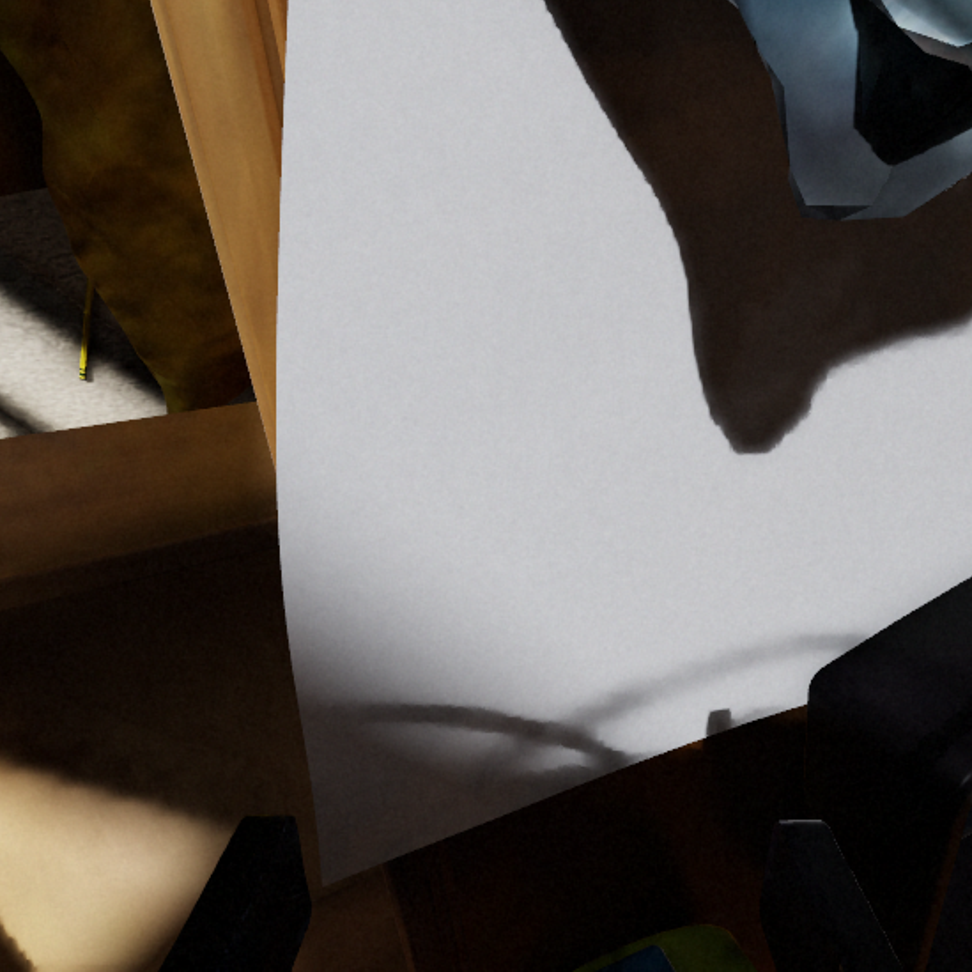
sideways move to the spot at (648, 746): 3.0 cm to the right
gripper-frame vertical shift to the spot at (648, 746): 3.5 cm down
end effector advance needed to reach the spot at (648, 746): 4.9 cm
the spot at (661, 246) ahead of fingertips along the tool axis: 4.1 cm
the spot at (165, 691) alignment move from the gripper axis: 18.2 cm to the left / 10.8 cm down
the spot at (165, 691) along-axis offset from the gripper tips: 15.2 cm
